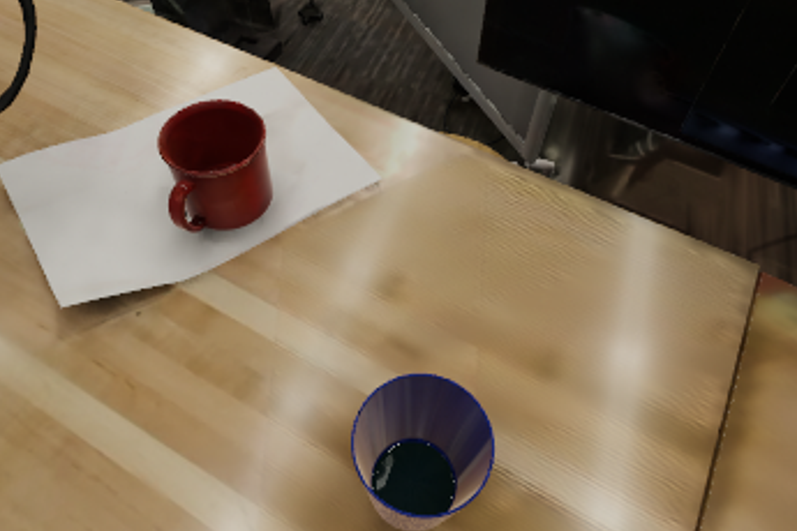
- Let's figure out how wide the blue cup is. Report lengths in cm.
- Around 8 cm.
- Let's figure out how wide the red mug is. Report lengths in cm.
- Around 8 cm.
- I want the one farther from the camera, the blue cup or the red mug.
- The red mug.
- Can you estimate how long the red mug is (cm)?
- Around 11 cm.
